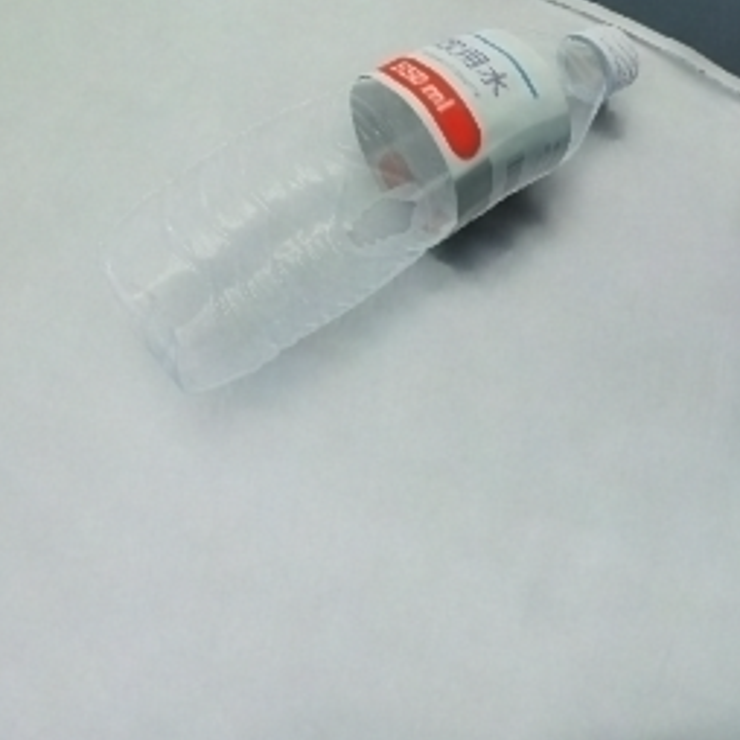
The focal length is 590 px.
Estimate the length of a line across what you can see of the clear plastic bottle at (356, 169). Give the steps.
Real size ≈ 6.3 cm
Edges: (309, 99), (416, 259)
Size in pixels = √((416 − 309)² + (259 − 99)²) = 192 px
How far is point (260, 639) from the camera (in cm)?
19.2
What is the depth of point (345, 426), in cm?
21.2
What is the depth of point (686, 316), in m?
0.23
